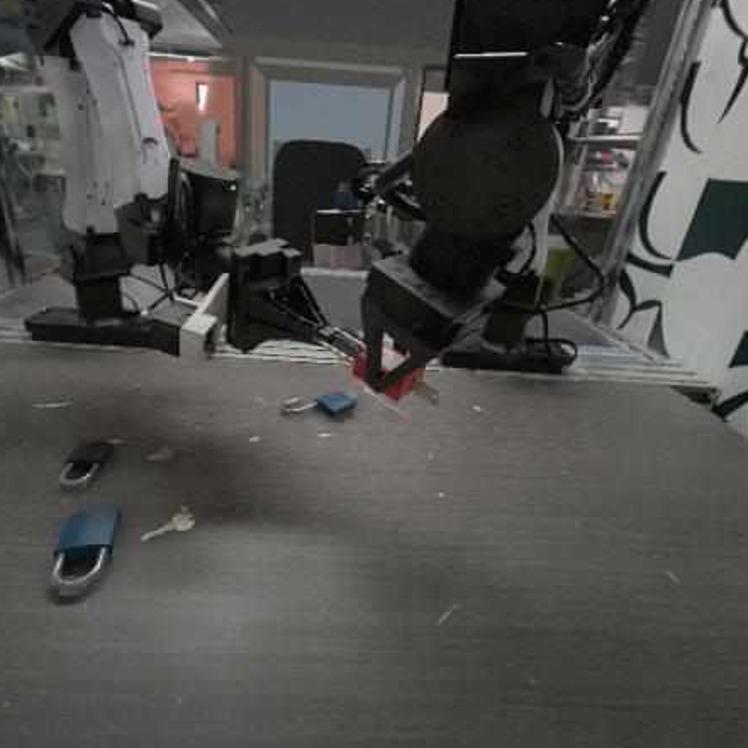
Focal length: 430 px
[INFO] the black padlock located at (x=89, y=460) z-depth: 0.390 m
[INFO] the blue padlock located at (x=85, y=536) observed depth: 0.311 m
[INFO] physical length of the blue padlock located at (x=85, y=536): 0.061 m
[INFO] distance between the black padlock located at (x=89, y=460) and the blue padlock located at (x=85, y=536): 0.095 m
